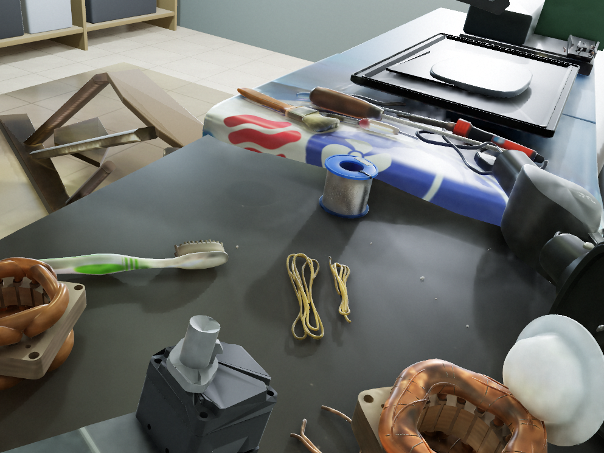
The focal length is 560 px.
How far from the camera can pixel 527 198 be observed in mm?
449

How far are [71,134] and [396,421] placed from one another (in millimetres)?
1877

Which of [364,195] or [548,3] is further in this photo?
[548,3]

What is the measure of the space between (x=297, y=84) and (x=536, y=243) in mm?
604

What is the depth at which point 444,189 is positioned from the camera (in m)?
0.699

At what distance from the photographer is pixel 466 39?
1.359 meters

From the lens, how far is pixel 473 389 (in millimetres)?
269

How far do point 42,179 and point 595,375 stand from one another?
188.0cm

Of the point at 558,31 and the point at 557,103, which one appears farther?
the point at 558,31

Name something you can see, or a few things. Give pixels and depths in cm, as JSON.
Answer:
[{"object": "white domed disc", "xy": [547, 347], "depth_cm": 25.7}, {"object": "brown handled screwdriver", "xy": [326, 95], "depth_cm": 84.1}, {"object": "copper wound motor stator", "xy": [8, 287], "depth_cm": 32.1}]

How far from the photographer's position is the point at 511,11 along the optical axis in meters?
1.371

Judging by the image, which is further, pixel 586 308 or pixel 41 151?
pixel 41 151

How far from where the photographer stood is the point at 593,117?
1055mm

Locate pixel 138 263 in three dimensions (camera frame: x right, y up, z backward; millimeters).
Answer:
(-113, -26, -387)

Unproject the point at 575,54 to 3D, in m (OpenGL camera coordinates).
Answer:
(0.646, 0.407, -1.319)

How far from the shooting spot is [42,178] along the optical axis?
6.029 feet

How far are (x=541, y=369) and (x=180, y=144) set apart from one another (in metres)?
1.191

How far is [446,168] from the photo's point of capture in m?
0.735
